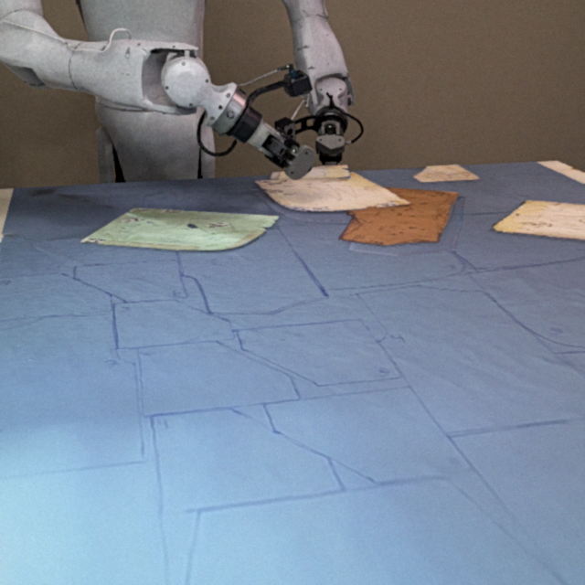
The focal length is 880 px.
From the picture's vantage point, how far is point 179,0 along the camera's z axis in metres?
1.646

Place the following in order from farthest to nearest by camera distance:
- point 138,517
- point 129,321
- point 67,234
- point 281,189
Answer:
point 281,189 → point 67,234 → point 129,321 → point 138,517

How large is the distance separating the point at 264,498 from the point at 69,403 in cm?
25.4

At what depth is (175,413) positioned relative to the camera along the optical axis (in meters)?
0.835

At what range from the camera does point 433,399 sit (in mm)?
859

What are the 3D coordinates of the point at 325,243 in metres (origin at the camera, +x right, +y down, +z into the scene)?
(0.051, -0.074, 1.341)

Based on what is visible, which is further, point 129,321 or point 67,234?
point 67,234

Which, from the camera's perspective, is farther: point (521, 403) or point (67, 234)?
point (67, 234)

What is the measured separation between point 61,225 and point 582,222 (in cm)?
85.0

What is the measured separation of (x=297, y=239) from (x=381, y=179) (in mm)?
438

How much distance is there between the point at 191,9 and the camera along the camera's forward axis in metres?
1.669

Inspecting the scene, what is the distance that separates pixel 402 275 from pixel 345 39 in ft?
7.887

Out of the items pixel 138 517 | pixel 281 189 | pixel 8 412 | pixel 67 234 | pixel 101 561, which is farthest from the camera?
pixel 281 189

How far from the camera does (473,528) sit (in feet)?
2.174

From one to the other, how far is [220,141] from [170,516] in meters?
2.879

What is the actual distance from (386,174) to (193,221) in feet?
1.648

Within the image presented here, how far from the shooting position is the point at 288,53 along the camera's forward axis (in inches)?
133.23

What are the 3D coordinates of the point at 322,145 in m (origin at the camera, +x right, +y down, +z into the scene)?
(0.062, -0.305, 1.836)

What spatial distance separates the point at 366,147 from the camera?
3.574 meters

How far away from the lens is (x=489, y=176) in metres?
1.758

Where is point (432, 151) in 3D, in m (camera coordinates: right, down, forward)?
(0.578, -0.582, 3.635)

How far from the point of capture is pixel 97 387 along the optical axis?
88.8 cm

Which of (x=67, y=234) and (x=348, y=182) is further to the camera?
(x=348, y=182)
